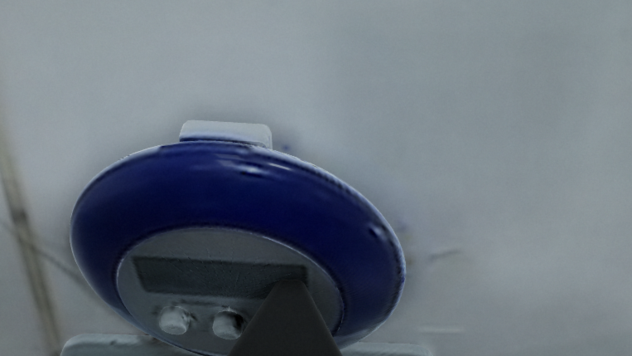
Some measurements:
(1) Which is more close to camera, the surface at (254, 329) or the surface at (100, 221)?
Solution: The surface at (254, 329)
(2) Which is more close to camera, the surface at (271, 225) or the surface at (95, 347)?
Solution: The surface at (271, 225)
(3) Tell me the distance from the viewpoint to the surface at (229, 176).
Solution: Approximately 99 millimetres
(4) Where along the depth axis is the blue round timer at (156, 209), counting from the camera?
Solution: Approximately 103 millimetres
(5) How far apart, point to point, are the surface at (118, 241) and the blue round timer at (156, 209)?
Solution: Approximately 12 millimetres
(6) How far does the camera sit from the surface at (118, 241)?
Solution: Approximately 109 millimetres
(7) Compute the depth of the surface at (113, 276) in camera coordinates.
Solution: Approximately 115 millimetres
